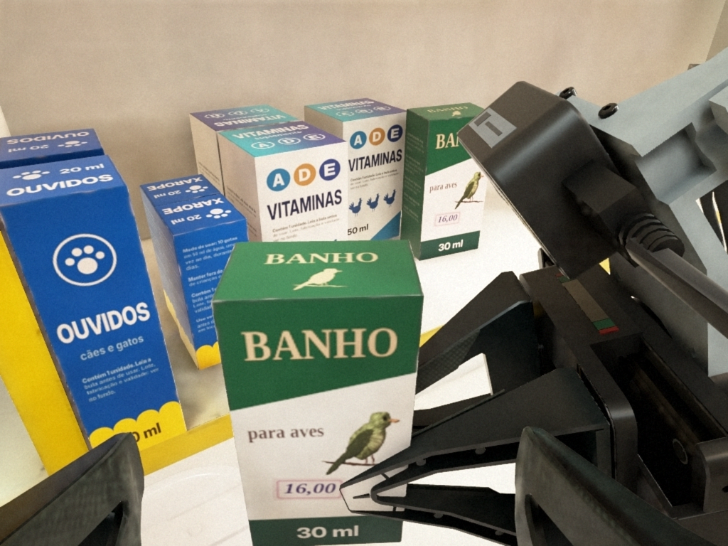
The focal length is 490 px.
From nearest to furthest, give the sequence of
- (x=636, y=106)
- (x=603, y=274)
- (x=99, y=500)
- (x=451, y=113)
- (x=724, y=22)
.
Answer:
(x=99, y=500) → (x=636, y=106) → (x=603, y=274) → (x=451, y=113) → (x=724, y=22)

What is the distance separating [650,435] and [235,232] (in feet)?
0.59

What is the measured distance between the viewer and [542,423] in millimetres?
122

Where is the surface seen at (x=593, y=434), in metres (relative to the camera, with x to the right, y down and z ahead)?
(0.055, 0.039, 0.118)

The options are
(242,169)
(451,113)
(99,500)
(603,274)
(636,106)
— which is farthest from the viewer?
(451,113)

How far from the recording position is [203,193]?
0.25 m

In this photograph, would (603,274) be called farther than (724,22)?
No

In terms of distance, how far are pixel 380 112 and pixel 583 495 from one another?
303 mm

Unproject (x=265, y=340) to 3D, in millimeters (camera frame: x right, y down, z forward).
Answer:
(-25, 17, 123)

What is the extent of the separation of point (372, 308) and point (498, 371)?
2.92 inches

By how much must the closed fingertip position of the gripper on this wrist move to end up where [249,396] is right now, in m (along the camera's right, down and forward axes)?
(-0.024, -0.004, 0.035)

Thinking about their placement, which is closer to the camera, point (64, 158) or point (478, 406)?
point (478, 406)

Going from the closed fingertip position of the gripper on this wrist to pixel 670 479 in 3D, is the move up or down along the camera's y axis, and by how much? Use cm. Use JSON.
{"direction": "down", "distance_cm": 2.3}

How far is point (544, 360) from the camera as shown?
17.2 cm

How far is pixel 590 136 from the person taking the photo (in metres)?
0.11

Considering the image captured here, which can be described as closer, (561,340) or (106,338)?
(561,340)

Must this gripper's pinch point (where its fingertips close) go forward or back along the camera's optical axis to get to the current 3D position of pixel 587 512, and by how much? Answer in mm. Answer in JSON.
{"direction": "back", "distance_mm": 27}

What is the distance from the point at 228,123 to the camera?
11.76 inches

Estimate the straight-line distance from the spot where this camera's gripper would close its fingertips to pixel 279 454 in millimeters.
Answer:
53

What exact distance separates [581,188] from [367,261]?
2.21 inches

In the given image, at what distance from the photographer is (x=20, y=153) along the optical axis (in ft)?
0.61

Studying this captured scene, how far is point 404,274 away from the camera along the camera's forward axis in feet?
0.42

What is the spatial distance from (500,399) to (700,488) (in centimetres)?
4.7

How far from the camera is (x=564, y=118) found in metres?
0.11

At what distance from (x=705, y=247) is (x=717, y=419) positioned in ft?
0.12

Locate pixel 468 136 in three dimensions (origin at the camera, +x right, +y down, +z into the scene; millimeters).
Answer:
(28, -37, 132)

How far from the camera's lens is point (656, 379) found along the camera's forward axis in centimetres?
12.7
